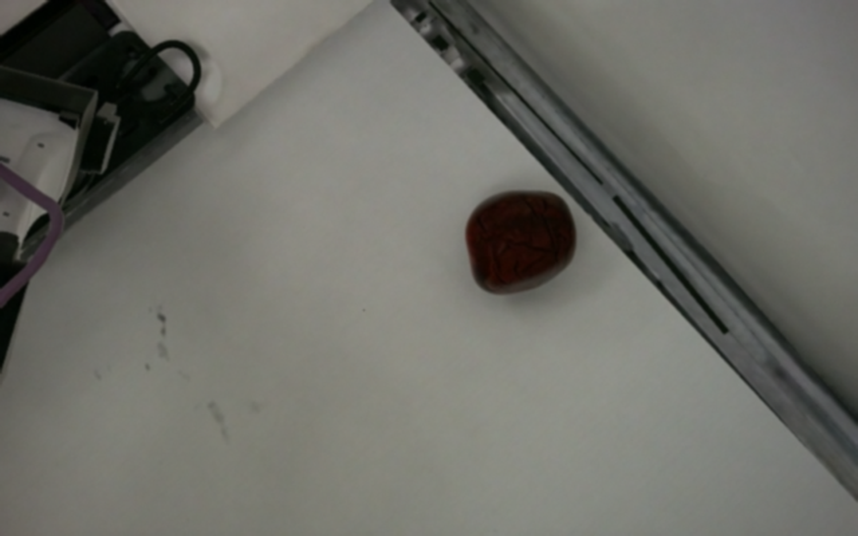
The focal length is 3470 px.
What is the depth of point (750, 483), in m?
2.155
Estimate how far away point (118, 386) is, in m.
2.129
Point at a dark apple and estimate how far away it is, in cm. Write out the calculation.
Location: (524, 257)
Opposite edges: (468, 250), (576, 230)
Size in pixels = √((576 - 468)² + (250 - 230)²) = 110 px
Real size ≈ 6.9 cm
Depth = focal length × real size / size in pixels = 3470 × 6.9 / 110 = 217.7 cm
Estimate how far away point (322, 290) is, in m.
2.163
